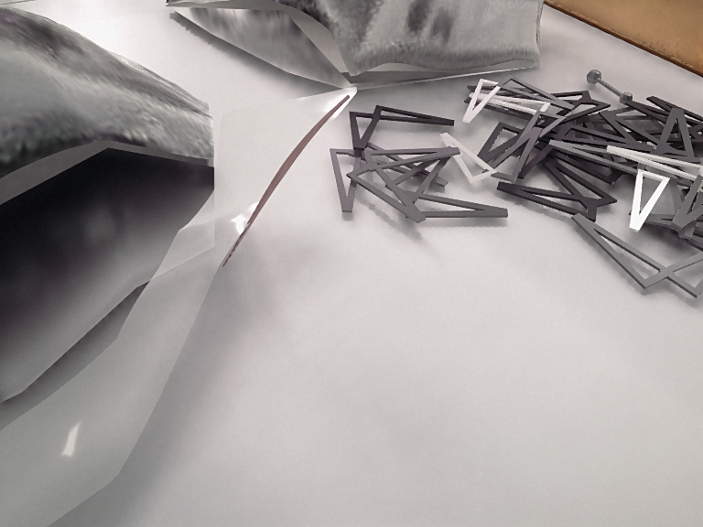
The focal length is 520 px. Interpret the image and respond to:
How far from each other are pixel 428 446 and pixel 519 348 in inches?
0.95

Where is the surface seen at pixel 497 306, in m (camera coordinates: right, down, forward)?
(0.025, 0.008, 0.091)

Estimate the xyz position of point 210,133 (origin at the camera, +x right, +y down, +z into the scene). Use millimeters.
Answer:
(-23, -22, 87)

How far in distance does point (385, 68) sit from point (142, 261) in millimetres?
109

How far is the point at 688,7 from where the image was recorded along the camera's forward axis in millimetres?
171

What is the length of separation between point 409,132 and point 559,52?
84 mm

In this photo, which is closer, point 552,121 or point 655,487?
point 655,487

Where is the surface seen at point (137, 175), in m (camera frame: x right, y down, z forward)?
(-0.031, -0.013, 0.075)

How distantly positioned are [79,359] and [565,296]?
0.266ft

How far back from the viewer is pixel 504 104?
138mm

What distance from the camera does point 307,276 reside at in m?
0.094

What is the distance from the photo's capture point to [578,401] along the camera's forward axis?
78 millimetres

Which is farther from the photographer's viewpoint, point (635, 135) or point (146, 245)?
point (635, 135)

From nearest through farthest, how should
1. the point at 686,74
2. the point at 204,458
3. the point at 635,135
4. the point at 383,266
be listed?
the point at 204,458, the point at 383,266, the point at 635,135, the point at 686,74

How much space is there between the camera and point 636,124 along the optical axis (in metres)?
0.145

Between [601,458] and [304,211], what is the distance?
0.068 m

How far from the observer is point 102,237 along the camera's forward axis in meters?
0.075

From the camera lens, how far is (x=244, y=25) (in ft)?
0.530

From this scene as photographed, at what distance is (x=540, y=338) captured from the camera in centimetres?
8.6

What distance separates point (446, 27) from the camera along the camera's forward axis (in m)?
0.146

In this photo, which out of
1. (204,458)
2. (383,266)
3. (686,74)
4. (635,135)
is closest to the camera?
(204,458)

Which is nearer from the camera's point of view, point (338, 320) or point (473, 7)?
point (338, 320)

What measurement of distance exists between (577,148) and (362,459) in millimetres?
90
